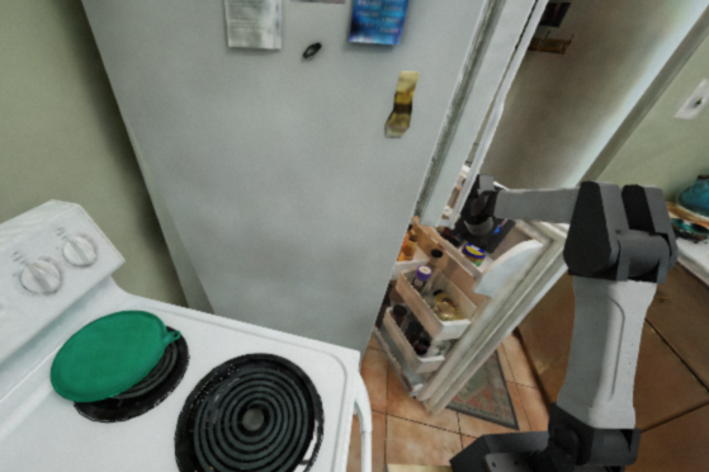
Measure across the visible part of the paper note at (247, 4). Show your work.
True span ≈ 9.4 cm
Opposite edges: (224, 4), (281, 4)
Apparent span = 281 - 224 = 57 px
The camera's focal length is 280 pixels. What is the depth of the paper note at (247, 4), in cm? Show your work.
Distance = focal length · true span / apparent span = 280 · 9.4 / 57 = 46.2 cm
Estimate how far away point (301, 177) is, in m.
0.613
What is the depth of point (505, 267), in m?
0.745
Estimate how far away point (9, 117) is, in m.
0.489
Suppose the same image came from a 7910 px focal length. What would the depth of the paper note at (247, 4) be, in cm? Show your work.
Distance = focal length · true span / apparent span = 7910 · 9.4 / 57 = 1304.5 cm
